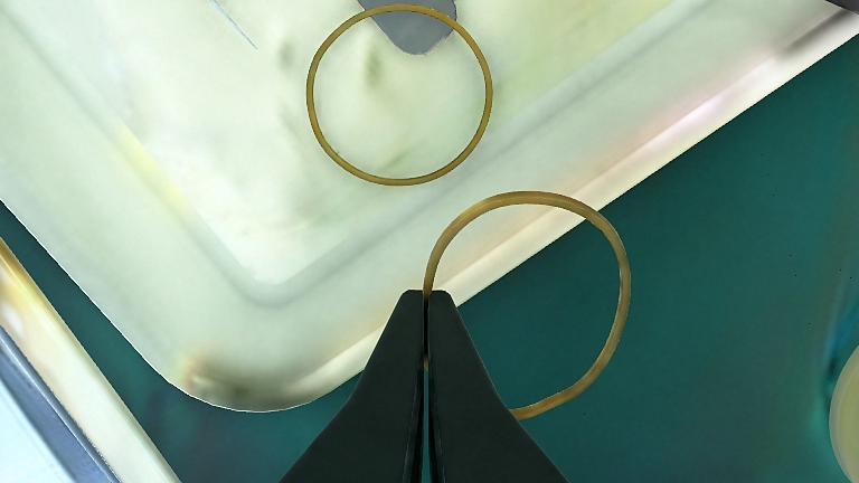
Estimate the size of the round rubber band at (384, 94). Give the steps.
Real size ≈ 4.5 cm
Edges: (306, 94), (493, 94)
Size in pixels = 493 - 306 = 187 px
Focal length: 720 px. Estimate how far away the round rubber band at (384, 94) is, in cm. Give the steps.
Distance from the camera = focal length × real size / size in pixels = 720 × 4.5 / 187 = 17.3 cm
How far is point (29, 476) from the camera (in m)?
0.203
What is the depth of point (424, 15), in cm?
17.0
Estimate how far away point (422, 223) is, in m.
0.181
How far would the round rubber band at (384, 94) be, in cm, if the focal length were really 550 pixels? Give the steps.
Distance from the camera = focal length × real size / size in pixels = 550 × 4.5 / 187 = 13.2 cm
